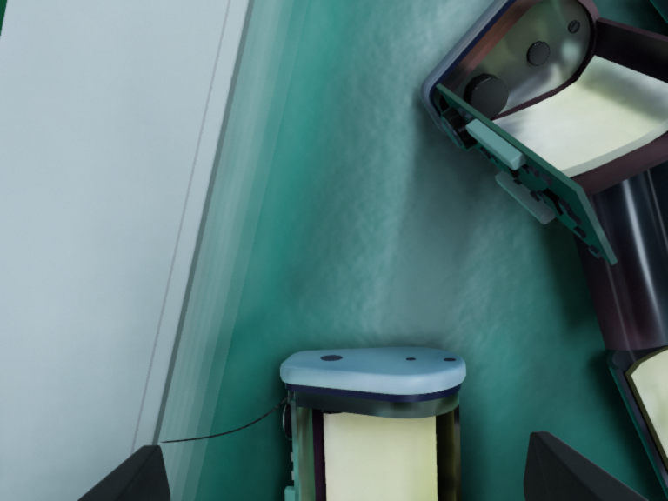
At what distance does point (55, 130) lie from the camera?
0.124 metres

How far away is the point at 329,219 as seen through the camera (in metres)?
0.125

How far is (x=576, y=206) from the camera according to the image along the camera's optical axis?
0.076 meters

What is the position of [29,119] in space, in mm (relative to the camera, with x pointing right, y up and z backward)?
(-64, 28, -124)

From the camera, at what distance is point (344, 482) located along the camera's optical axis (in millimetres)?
125

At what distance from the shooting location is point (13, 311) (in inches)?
4.99

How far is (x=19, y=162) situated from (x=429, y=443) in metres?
0.104

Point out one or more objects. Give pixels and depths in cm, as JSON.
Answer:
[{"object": "component", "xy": [337, 418], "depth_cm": 12.4}]

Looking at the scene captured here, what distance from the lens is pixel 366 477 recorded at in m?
0.126

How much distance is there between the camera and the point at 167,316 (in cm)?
12.7

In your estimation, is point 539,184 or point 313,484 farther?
point 313,484

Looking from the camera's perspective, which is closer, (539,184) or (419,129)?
(539,184)

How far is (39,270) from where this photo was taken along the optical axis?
0.126 meters

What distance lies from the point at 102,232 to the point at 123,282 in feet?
0.037

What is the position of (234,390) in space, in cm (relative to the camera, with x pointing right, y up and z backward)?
(-2.2, -3.0, -12.8)

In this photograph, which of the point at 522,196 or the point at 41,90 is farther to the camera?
the point at 41,90

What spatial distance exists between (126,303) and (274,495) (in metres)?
0.053

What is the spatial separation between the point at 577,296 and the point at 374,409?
5.2 cm
